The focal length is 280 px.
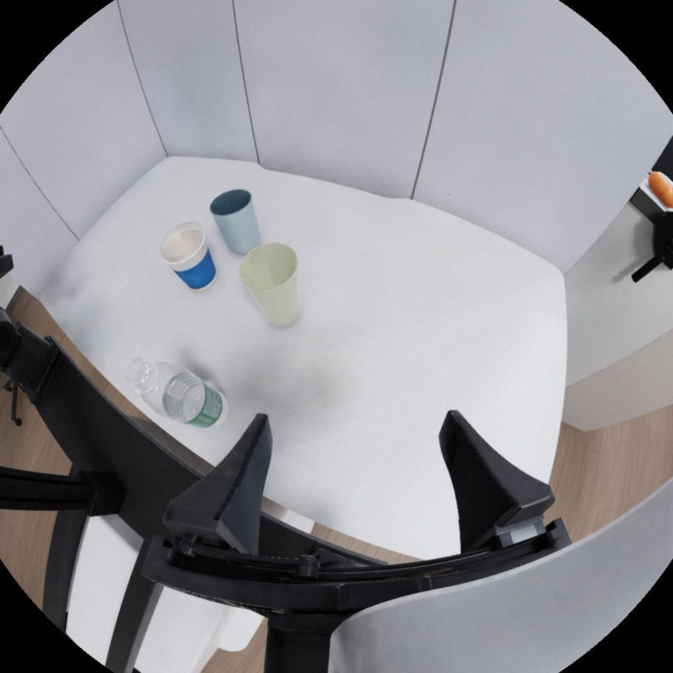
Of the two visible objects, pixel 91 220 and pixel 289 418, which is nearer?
pixel 289 418

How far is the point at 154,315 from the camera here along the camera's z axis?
0.415 meters

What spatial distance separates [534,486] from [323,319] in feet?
1.179

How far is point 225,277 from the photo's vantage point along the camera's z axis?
1.466ft

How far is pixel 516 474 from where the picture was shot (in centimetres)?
8.5

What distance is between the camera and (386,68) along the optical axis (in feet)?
1.004

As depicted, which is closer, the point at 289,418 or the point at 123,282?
the point at 289,418

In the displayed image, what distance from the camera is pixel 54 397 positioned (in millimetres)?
301

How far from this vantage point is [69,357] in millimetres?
345

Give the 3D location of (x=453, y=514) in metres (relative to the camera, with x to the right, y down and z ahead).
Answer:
(0.154, 0.235, 0.293)

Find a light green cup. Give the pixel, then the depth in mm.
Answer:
(271, 278), 384 mm

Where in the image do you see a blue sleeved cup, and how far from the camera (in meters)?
(195, 271), 0.385 meters

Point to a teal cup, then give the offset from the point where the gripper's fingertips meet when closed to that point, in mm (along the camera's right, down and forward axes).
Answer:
(223, 209), offset (-209, -269, 285)

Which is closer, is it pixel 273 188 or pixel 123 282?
pixel 123 282

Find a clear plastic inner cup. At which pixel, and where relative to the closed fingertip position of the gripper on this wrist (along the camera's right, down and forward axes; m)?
(182, 242), offset (-0.268, -0.202, 0.257)

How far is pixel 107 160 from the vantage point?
482mm

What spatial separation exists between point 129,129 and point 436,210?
2.919ft

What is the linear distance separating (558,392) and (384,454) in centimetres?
32.2

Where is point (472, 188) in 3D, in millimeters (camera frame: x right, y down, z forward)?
(267, -291, 448)

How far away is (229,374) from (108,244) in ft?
1.706

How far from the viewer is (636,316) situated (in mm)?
411
